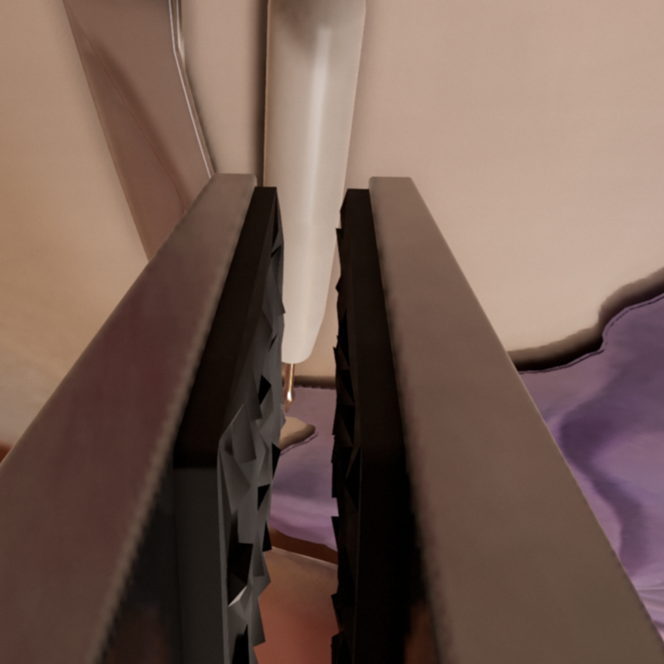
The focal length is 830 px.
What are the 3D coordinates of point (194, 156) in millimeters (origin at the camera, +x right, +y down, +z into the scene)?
(-18, -23, 108)

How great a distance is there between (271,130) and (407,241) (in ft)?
0.15

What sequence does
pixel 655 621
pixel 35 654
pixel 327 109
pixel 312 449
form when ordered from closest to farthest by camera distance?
1. pixel 35 654
2. pixel 327 109
3. pixel 312 449
4. pixel 655 621

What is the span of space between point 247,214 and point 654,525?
14.3cm

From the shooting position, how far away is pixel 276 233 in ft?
0.23

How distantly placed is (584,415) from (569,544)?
131 millimetres

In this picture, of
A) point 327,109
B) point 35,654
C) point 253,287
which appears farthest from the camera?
point 327,109

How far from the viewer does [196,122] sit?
0.10 metres

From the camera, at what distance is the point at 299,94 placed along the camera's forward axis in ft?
0.31

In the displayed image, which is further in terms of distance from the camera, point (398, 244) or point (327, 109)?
point (327, 109)

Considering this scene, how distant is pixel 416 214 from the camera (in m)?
0.07

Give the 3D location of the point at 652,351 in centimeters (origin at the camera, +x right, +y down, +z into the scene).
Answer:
(5.4, 0.3, 14.1)

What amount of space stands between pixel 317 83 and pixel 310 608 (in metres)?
0.14

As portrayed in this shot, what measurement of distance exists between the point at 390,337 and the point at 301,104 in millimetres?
56

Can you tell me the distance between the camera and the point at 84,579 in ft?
0.09

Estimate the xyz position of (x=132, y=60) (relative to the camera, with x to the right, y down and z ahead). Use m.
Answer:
(-0.023, -0.032, 0.097)

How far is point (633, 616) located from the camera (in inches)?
1.08

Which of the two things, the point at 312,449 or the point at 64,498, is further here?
the point at 312,449

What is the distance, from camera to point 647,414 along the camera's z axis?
15.2 cm

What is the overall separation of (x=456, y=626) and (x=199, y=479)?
0.01 m

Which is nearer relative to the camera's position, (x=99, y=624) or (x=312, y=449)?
(x=99, y=624)

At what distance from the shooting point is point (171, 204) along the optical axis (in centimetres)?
11.6

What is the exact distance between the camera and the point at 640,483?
166 millimetres
